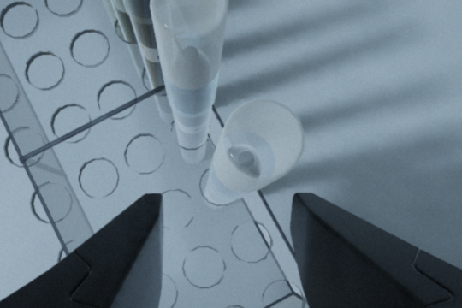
1. In this picture, the surface at 253,71 is left of the gripper or right?
Right.
2. In this picture, the surface at 335,25 is left of the gripper or right?
Right.
3. In this picture, the surface at 435,153 is left of the gripper or right?
Right.
4. Guess how far the surface at 435,153 is from the lens.
19.0 cm.
5. Forward gap along the gripper's pointing direction between gripper tips and the surface at 335,25?
10.4 cm.
6. how about the surface at 335,25, up or down from the gripper axis in the gripper cam?
Up.
7. Along the line the hand is pointing, how far ahead of the fingertips does the surface at 253,71 lie?
9.5 cm.
